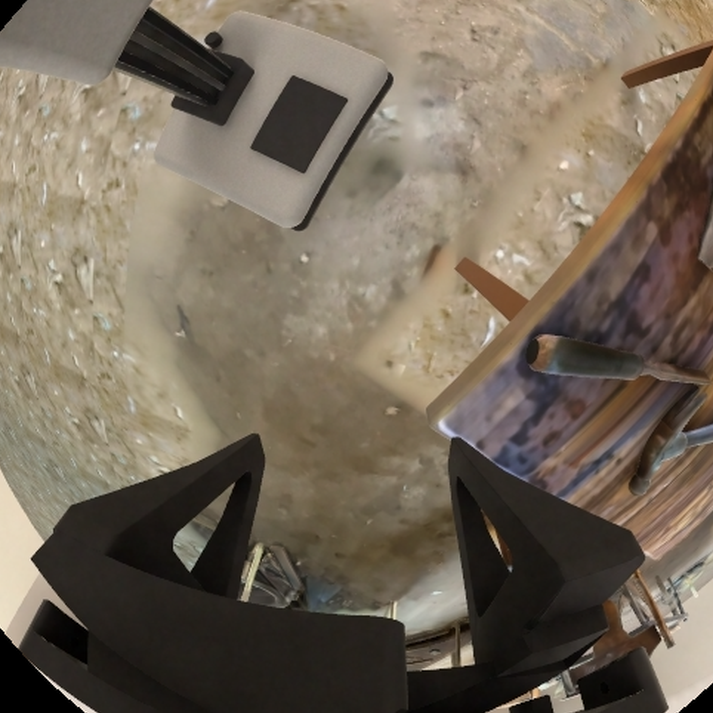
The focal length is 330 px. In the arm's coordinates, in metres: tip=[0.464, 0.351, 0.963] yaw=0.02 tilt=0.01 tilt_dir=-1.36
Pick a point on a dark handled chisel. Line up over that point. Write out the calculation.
Dark handled chisel: at (590, 364)
Spot straight below the gripper: (377, 234)
Gap right in the image ≈ 0.156 m
Gap up in the image ≈ -0.013 m
Image right, in the arm's axes = (cos(yaw), sin(yaw)) = (cos(0.02), sin(0.02)) = (1.000, 0.020)
Image up, in the arm's axes = (-sin(yaw), cos(yaw)) = (-0.020, 1.000)
Move = gap right × image right + gap up × image up = 0.156 × (1.000, 0.020) + (-0.013) × (-0.020, 1.000) = (0.156, -0.010) m
Goal = tip + move = (0.464, 0.351) + (0.156, -0.010) = (0.620, 0.341) m
Length of the move = √(0.156² + (-0.010)²) = 0.156 m
Lined up before the move (within 0.02 m)? 0.156 ≥ 0.02, so no
